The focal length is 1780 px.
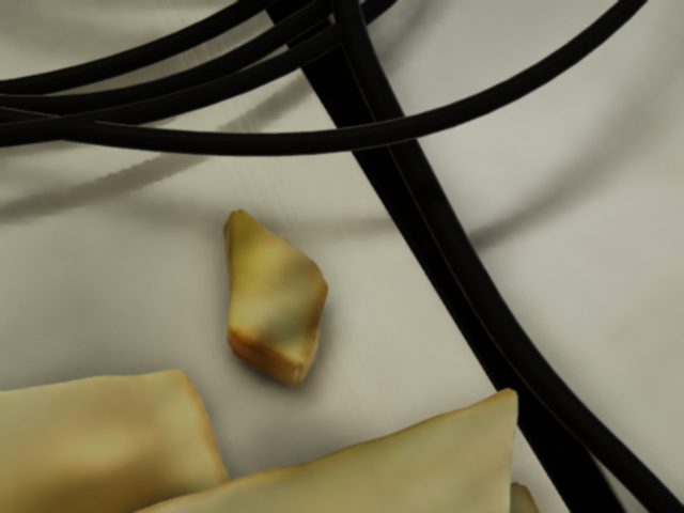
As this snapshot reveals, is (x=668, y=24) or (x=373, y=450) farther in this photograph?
(x=668, y=24)

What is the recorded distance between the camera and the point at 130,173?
0.411 metres

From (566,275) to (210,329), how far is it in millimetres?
89

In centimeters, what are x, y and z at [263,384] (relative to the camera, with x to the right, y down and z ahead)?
(-1.7, 2.8, 39.2)

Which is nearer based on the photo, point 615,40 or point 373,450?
point 373,450

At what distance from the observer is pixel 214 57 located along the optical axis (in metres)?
0.427

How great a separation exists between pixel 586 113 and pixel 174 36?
0.346ft

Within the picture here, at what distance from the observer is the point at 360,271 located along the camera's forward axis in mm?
407

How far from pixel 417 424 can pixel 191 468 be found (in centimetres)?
4.8

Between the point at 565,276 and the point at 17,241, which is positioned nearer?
the point at 17,241

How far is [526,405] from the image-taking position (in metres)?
0.432

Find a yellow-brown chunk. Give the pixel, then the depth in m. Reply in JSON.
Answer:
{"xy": [285, 276], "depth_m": 0.391}

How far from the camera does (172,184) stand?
1.349ft

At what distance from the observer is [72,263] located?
0.400 meters

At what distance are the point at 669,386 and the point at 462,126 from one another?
0.082 m

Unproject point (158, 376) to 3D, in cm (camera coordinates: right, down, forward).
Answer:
(-3.9, 2.5, 37.7)

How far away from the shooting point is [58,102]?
15.93 inches

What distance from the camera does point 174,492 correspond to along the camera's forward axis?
36.7 centimetres

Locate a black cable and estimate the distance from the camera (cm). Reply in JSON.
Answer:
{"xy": [644, 494], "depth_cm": 38.4}
